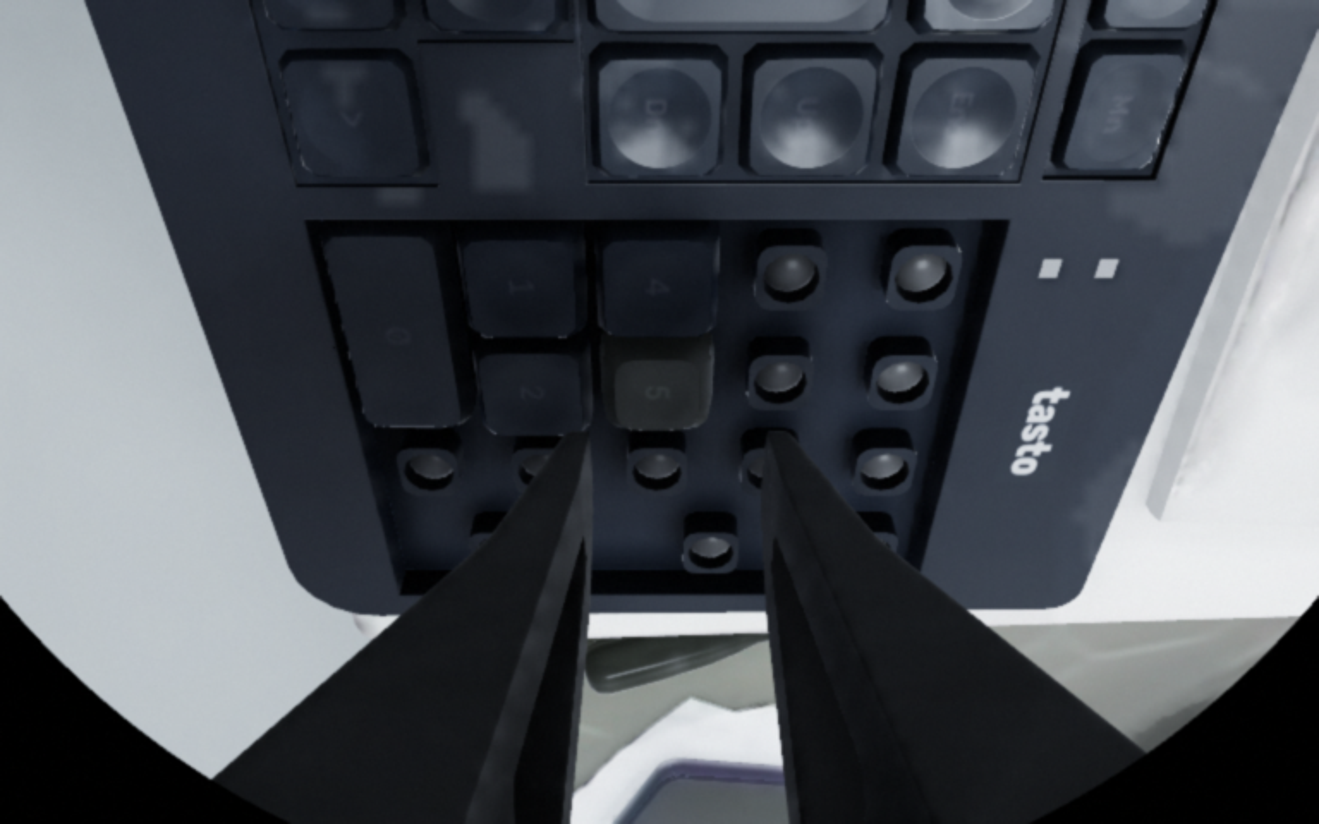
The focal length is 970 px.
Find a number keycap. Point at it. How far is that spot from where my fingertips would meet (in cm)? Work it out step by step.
Where the fingertips would meet: pixel (677, 463), depth ~ 13.8 cm
Number keycap: pixel (646, 272), depth ~ 13.6 cm
Forward = object depth - fingertip depth = 13.6 - 13.8 = -0.2 cm
Right of the fingertips ~ -0.4 cm
Down from the fingertips ~ -2.7 cm
Distance = sqrt(forward**2 + right**2 + down**2) = sqrt((-0.2)**2 + (-0.4)**2 + (-2.7)**2) = 2.7 cm
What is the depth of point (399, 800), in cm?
6.5
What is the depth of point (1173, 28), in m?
0.116
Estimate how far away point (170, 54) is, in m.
0.119
